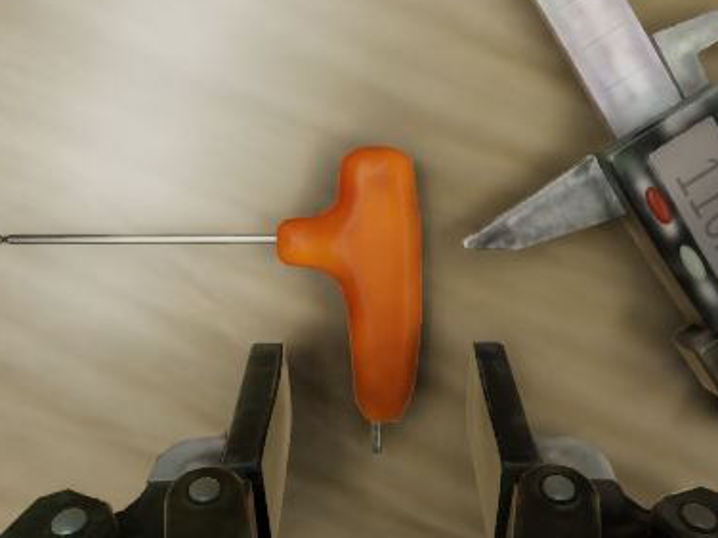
Give me the depth of pixel [657, 279]. Round it. Write numbers in words.
Answer:
sixteen centimetres
Give me the depth of pixel [527, 62]. Round it. Write numbers in words.
Answer:
sixteen centimetres
Give me the depth of pixel [207, 161]. Round it. Write numbers in words.
Answer:
sixteen centimetres
